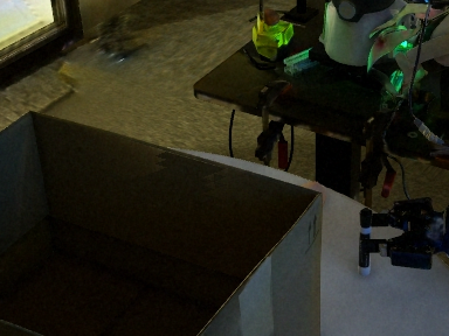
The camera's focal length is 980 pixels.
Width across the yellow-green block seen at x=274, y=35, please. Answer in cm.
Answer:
~8cm
